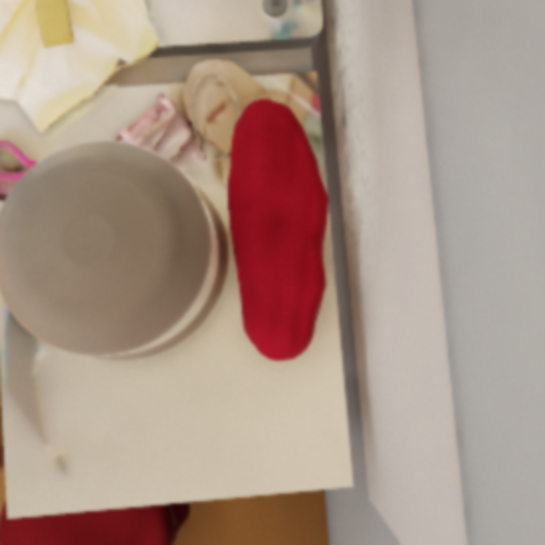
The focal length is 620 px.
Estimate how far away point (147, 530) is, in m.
1.376
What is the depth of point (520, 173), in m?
0.427
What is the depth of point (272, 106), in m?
0.875
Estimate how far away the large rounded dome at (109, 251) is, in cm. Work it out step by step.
True span ≈ 25.9 cm
Edges: (109, 140), (109, 360)
Span in pixels = 360 - 140 = 220 px
Distance = focal length × true span / span in pixels = 620 × 25.9 / 220 = 73.0 cm
